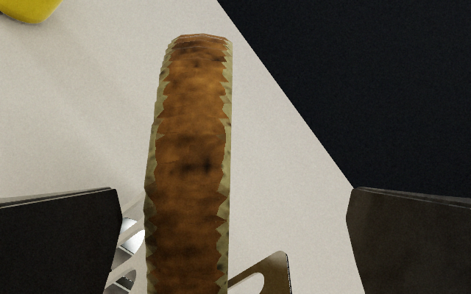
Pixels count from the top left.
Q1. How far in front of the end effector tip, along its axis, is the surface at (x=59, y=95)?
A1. About 5.0 inches.

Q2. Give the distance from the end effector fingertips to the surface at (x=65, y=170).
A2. About 5.1 inches.

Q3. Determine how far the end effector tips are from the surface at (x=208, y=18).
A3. About 16.9 inches.

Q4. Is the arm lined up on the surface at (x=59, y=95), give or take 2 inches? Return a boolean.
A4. False

